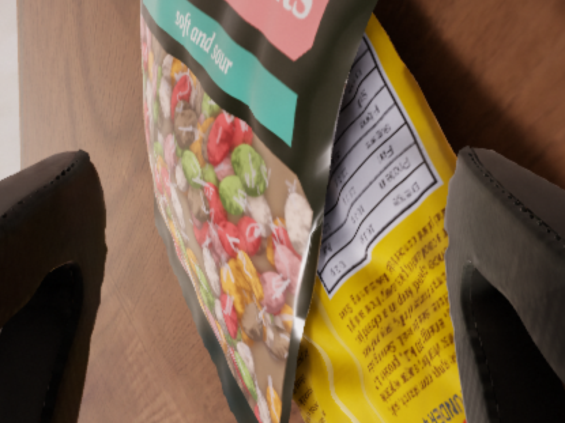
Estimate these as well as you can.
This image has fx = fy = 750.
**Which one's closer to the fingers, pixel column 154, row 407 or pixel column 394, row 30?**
Pixel column 394, row 30.

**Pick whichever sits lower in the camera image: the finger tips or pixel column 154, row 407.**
In the camera image, pixel column 154, row 407 appears lower than the finger tips.

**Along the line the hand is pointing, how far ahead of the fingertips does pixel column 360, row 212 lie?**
Approximately 1.3 inches.

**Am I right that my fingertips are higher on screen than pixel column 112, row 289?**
Yes.

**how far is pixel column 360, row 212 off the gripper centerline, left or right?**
0.6 inches right, roughly.

